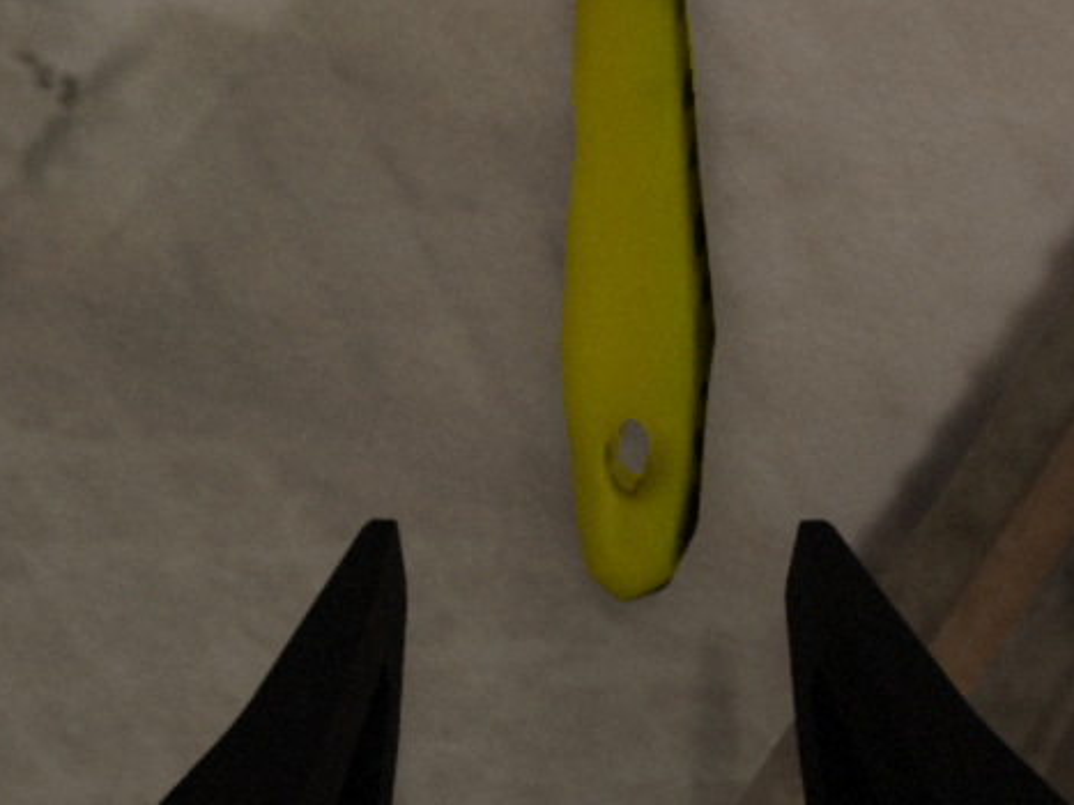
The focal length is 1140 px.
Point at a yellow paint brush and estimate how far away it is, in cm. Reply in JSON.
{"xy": [612, 307], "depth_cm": 15.9}
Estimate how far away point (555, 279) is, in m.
0.166
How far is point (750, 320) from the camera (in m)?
0.167
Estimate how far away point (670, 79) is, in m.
0.155
